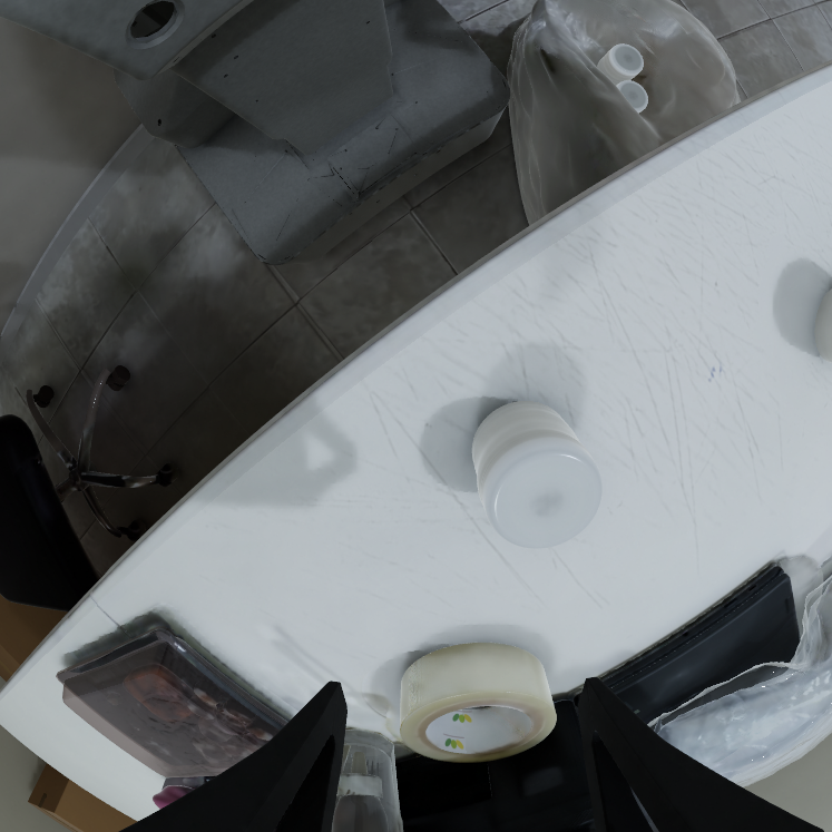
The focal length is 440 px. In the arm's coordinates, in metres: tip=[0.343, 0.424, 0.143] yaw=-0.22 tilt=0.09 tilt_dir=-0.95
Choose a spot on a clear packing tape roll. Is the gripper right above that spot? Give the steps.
Clear packing tape roll: pixel (429, 686)
Spot straight below the gripper: (442, 467)
Gap right in the picture ≈ -0.014 m
Gap up in the picture ≈ -0.151 m
Picture right, in the arm's axes = (cos(yaw), sin(yaw)) = (cos(-0.22), sin(-0.22)) = (0.976, -0.218)
Picture up, in the arm's axes = (-sin(yaw), cos(yaw)) = (0.218, 0.976)
Move = gap right · picture right + gap up · picture up = -0.014 · (0.976, -0.218) + (-0.151) · (0.218, 0.976) = (-0.047, -0.144) m
New position = tip + move = (0.343, 0.424) + (-0.047, -0.144) = (0.296, 0.280) m
Distance to move = √((-0.047)² + (-0.144)²) = 0.151 m
Lined up (within 0.02 m)? 0.151 ≥ 0.02, so no
